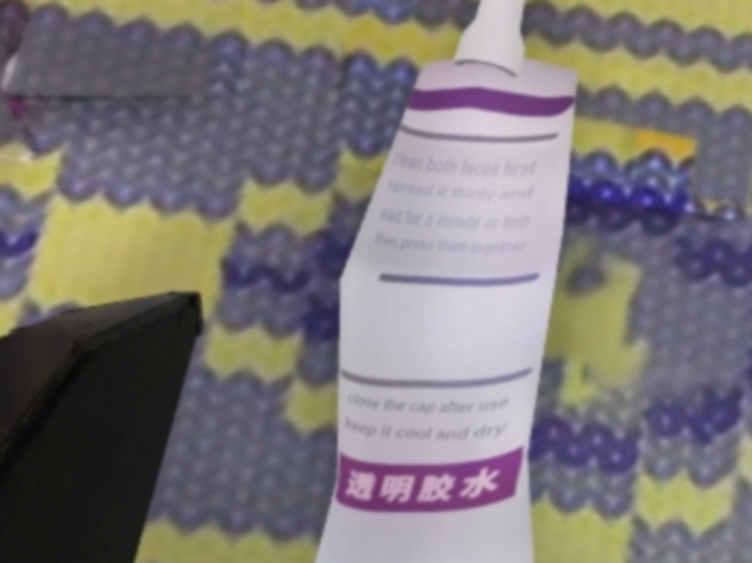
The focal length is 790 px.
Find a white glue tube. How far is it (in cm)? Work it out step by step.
Position in the image: (432, 411)
Endpoints: (340, 350), (541, 366)
Size in the image = sqrt((541 - 340)^2 + (366 - 350)^2) = 202 px
Real size ≈ 4.2 cm
Depth = focal length * real size / size in the image = 790 * 4.2 / 202 = 16.4 cm
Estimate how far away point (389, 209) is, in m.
0.163
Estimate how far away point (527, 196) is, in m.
0.166
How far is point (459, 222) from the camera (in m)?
0.162
